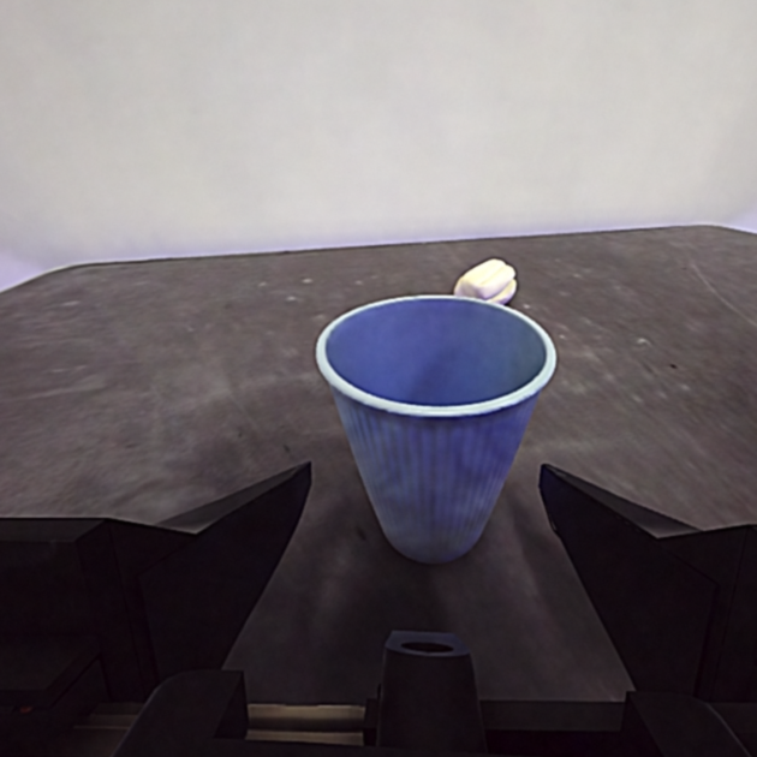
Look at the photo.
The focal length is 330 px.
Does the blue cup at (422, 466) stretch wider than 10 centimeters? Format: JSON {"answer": false}
